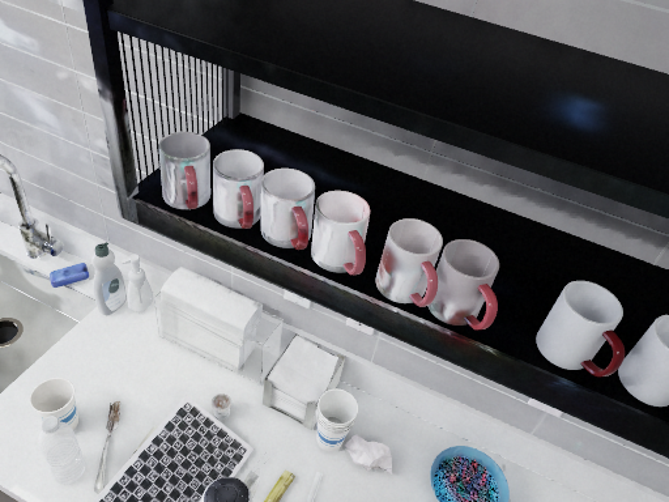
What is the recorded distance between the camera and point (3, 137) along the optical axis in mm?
1488

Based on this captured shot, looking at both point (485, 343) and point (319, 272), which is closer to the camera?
point (485, 343)

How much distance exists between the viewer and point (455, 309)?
2.431ft

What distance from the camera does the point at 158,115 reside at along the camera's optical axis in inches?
46.99

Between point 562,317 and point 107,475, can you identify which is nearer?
point 562,317

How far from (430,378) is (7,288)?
1.33 meters

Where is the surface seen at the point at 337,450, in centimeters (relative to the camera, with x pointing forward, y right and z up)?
(131.7, 0.8, -46.7)

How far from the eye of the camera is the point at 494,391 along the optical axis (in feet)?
4.12

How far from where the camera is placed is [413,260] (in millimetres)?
724

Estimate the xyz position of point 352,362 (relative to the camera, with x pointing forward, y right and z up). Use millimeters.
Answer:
(1393, 44, -277)

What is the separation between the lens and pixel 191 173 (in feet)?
2.63

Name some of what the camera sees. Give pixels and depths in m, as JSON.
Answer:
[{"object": "dish soap bottle", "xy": [114, 292], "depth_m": 1.482}, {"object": "blue sponge", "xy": [69, 275], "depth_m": 1.563}, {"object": "mug", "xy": [404, 280], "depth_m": 0.749}]

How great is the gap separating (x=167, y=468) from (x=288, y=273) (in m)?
0.63

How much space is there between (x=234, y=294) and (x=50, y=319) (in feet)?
2.27

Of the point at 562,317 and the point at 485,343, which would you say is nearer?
the point at 562,317

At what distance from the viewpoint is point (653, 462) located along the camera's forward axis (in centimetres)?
117.7

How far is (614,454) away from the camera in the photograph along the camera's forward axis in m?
1.21

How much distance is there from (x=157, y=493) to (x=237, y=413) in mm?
260
